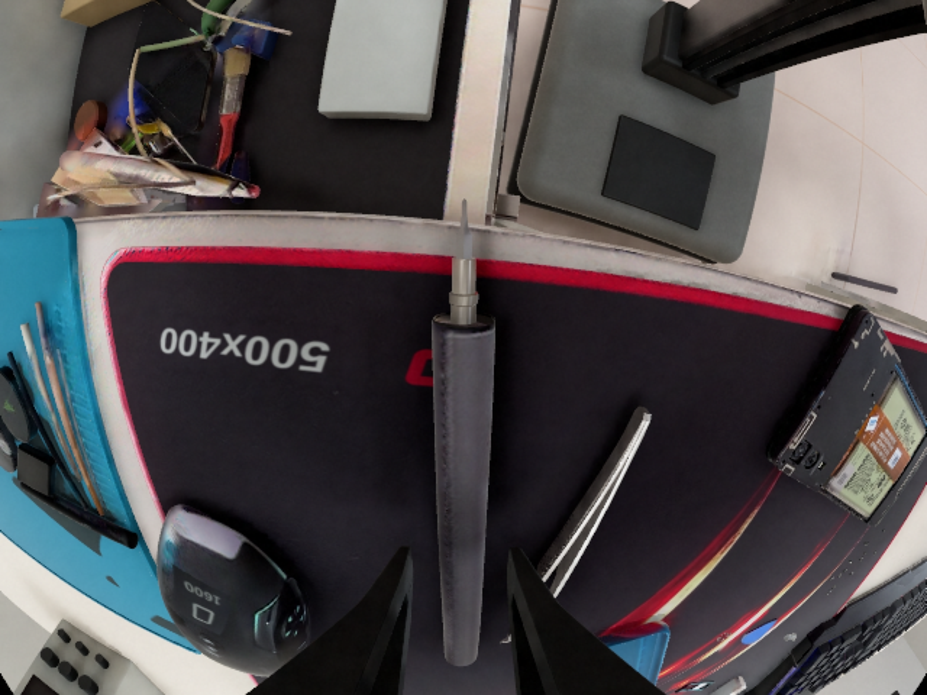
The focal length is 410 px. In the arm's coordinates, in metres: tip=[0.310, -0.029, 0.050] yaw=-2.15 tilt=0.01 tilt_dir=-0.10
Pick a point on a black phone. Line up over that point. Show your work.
Black phone: at (856, 469)
Spot straight below the gripper: (460, 551)
Offset right in the image ≈ 0.190 m
Offset up in the image ≈ 0.005 m
Image right, in the arm's axes = (cos(yaw), sin(yaw)) = (cos(-2.15), sin(-2.15)) = (-0.547, -0.837)
Image up, in the arm's axes = (-sin(yaw), cos(yaw)) = (0.837, -0.547)
Move = offset right × image right + offset up × image up = 0.190 × (-0.547, -0.837) + 0.005 × (0.837, -0.547) = (-0.100, -0.162) m
Goal = tip + move = (0.310, -0.029) + (-0.100, -0.162) = (0.210, -0.191) m
Length of the move = √((-0.100)² + (-0.162)²) = 0.190 m
Already lined up (within 0.02 m)? 0.190 ≥ 0.02, so no
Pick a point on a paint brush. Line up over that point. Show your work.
Paint brush: at (241, 54)
Spot straight below the gripper: (460, 551)
Offset right in the image ≈ -0.148 m
Offset up in the image ≈ 0.220 m
Image right, in the arm's axes = (cos(yaw), sin(yaw)) = (cos(-2.15), sin(-2.15)) = (-0.547, -0.837)
Image up, in the arm's axes = (-sin(yaw), cos(yaw)) = (0.837, -0.547)
Move = offset right × image right + offset up × image up = -0.148 × (-0.547, -0.837) + 0.220 × (0.837, -0.547) = (0.265, 0.004) m
Goal = tip + move = (0.310, -0.029) + (0.265, 0.004) = (0.575, -0.025) m
Length of the move = √(0.265² + 0.004²) = 0.265 m
Already lined up (within 0.02 m)? 0.265 ≥ 0.02, so no
